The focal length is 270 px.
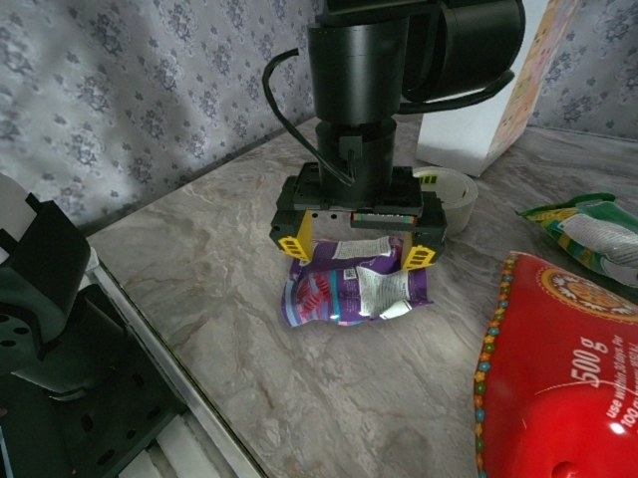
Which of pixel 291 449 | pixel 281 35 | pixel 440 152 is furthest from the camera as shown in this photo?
pixel 281 35

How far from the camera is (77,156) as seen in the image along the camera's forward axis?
42.3cm

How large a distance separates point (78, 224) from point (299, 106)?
553 millimetres

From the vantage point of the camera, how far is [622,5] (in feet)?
1.367

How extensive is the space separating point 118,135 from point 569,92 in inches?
31.91

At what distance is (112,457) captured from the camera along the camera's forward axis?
0.627ft

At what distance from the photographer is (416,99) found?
0.187m

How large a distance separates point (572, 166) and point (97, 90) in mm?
753

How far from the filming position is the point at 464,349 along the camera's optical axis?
9.80 inches

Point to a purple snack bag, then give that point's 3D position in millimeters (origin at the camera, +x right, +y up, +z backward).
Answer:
(337, 298), at (18, -57, -260)

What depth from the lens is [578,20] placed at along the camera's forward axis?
0.452 metres

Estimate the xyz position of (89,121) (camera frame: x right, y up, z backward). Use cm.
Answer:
(-35.3, 18.0, -41.7)

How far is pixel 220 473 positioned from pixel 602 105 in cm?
77.5

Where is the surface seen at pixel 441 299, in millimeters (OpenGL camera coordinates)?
(130, -64, -288)

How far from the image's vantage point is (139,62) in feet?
1.424

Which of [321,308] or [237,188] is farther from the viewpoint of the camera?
[237,188]

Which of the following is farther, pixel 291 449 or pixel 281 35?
pixel 281 35

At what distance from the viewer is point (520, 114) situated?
1.352ft

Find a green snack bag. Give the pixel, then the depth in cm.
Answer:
[595,246], 26.5 cm
